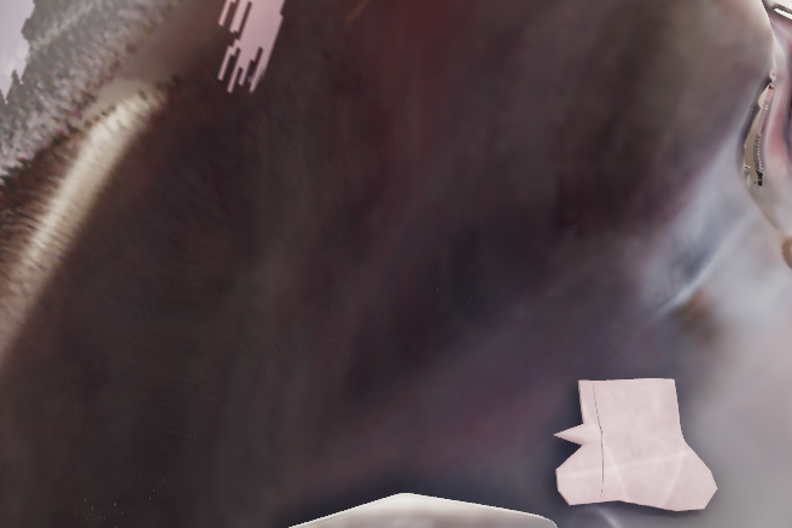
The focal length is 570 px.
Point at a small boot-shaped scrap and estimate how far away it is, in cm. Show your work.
Pixel: (644, 413)
Endpoints: (632, 379), (637, 503)
Span in the image = sqrt((637 - 632)^2 + (503 - 379)^2) = 124 px
Actual span ≈ 5.0 cm
Depth = focal length * actual span / span in the image = 570 * 5.0 / 124 = 23.0 cm
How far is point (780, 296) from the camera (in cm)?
29.0
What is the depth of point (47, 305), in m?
0.124
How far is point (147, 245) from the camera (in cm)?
12.6
